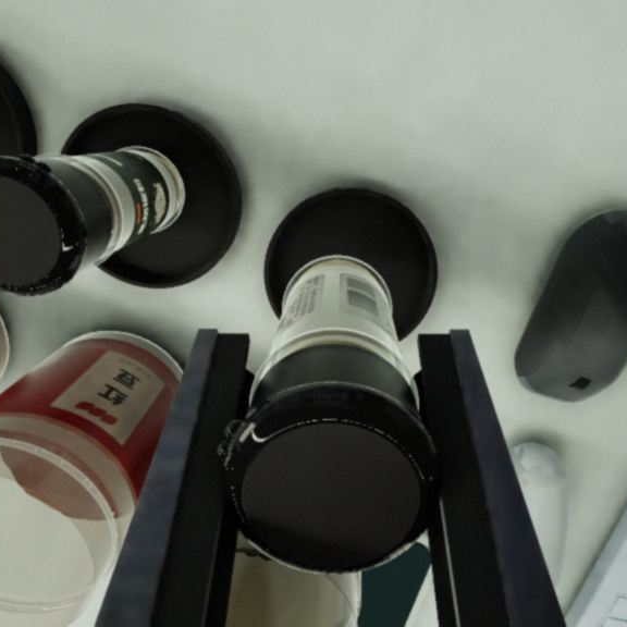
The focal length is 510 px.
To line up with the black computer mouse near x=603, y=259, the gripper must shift right.
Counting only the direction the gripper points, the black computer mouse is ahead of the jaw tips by 9.8 centimeters.
